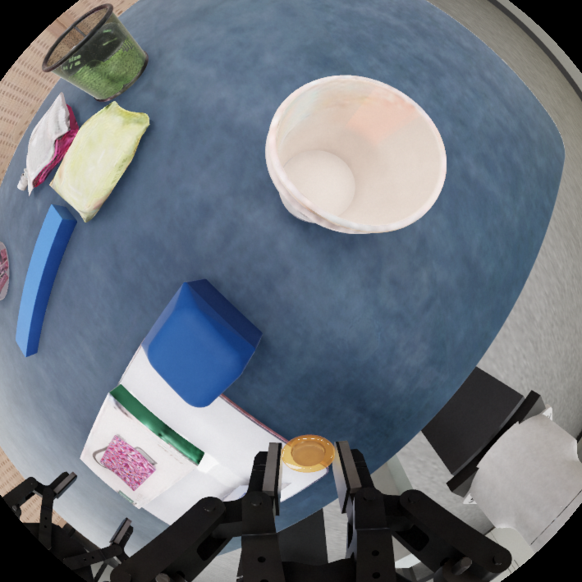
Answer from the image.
<question>What is the distance between the camera and the pink card @ (127,471)?</question>
<answer>The depth is 7.4 in.</answer>
<question>What is the distance between the camera and the yellow green snack bag @ (105,165)?</question>
<answer>The depth is 5.8 in.</answer>
<question>What is the distance between the camera and the white cup @ (357,140)?</question>
<answer>The depth is 5.0 in.</answer>
<question>What is the distance between the camera and the long blue block @ (37,294)?</question>
<answer>The depth is 6.8 in.</answer>
<question>What is the distance between the camera and the small orange dish @ (313,455)?</question>
<answer>The depth is 4.4 in.</answer>
<question>What is the distance between the camera and the mesh pen holder @ (125,65)?</question>
<answer>The depth is 5.3 in.</answer>
<question>Can you tell me which is farther away, the spot at pixel (185,373) or the spot at pixel (192,432)?</question>
<answer>The spot at pixel (192,432) is further away.</answer>
